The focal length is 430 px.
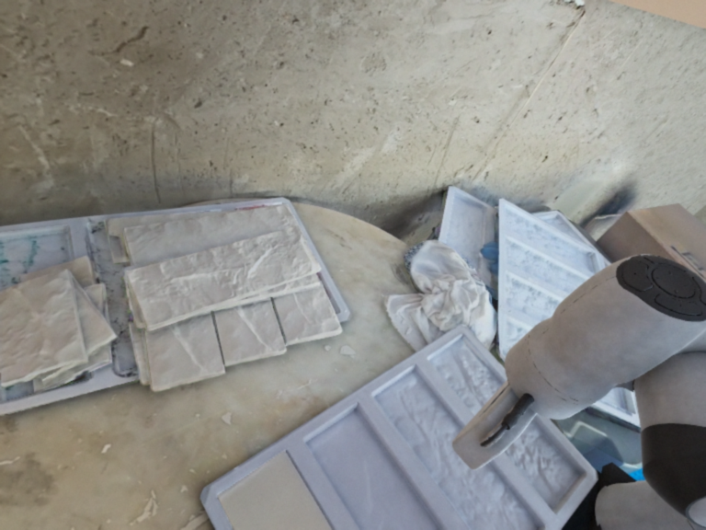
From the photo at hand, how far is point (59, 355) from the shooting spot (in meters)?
0.581

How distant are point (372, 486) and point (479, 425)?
273 mm

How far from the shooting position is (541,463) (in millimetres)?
717

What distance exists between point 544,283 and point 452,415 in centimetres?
46.9

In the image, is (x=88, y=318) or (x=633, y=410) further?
(x=633, y=410)

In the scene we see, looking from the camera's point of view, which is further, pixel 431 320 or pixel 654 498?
pixel 431 320

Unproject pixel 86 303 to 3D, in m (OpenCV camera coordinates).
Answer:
(-0.391, 0.056, 0.636)

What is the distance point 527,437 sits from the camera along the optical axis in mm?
741

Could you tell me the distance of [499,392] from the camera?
493mm

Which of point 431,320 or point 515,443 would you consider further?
point 431,320

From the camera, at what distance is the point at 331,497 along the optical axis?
588mm

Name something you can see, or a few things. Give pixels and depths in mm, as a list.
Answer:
- white rag (421, 316): 854 mm
- rectangular tile (189, 284): 675 mm

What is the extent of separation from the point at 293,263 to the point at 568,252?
32.49 inches

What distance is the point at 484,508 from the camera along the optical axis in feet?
2.117

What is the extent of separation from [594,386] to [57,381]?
0.645 metres

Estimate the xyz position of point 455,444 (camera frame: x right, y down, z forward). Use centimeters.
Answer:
(10.8, 18.9, 45.4)

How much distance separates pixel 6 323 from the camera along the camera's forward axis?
0.592 metres

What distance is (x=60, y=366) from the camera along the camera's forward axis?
0.574 metres
